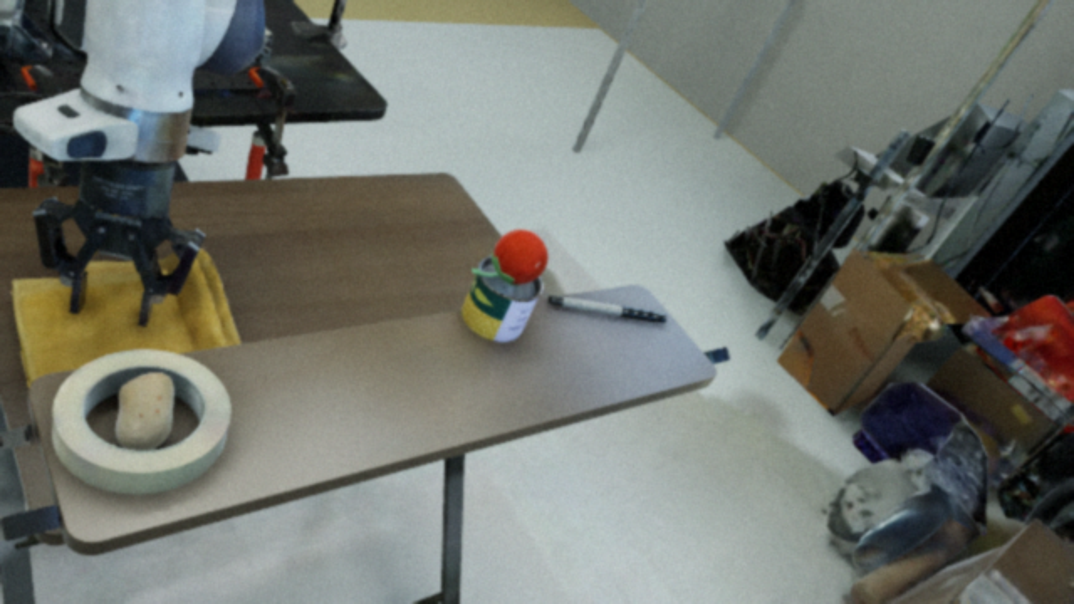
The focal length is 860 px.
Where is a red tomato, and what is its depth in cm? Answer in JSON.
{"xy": [517, 265], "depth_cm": 77.7}
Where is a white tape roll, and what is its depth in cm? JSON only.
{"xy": [83, 386], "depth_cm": 59.3}
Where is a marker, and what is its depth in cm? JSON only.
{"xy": [564, 304], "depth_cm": 89.8}
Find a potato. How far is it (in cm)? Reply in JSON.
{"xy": [155, 418], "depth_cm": 59.1}
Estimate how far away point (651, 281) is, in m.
2.58
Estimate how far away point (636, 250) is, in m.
2.68
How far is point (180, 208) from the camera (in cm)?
100.3
